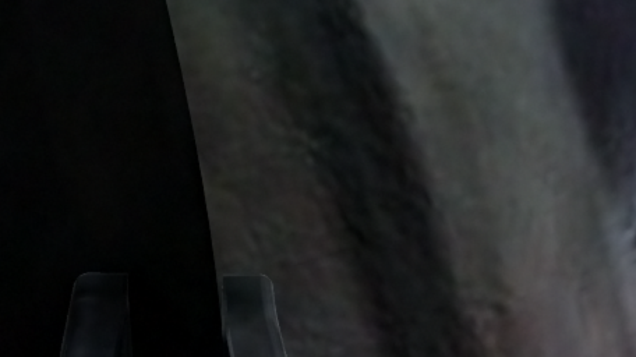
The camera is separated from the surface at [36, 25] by 16.9 cm.
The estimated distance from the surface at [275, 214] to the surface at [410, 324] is 2.8 cm.
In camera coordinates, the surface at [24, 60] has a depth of 17.2 cm.
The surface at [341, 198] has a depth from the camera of 19.2 cm.
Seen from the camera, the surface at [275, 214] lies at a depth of 19.9 cm.
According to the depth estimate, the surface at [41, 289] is 17.3 cm from the camera.
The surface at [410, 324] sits 19.5 cm from the camera.
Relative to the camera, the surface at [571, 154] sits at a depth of 17.2 cm.
